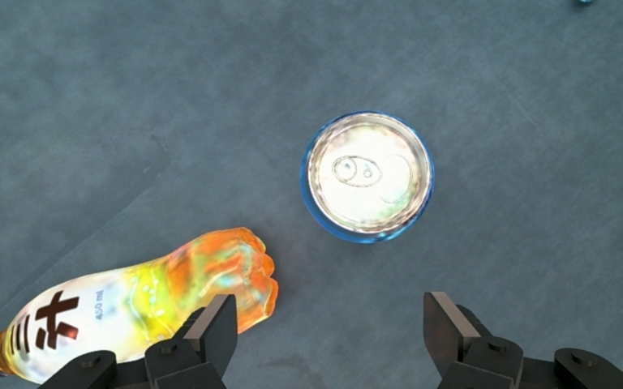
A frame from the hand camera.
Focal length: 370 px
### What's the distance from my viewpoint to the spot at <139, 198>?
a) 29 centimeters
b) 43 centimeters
a

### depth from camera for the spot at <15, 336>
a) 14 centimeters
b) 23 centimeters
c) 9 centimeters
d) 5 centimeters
b

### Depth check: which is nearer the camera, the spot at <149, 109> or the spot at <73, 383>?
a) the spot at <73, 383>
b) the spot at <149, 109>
a

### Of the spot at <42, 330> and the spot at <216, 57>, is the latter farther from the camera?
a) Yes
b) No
a

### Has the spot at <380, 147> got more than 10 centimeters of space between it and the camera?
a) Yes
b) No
a

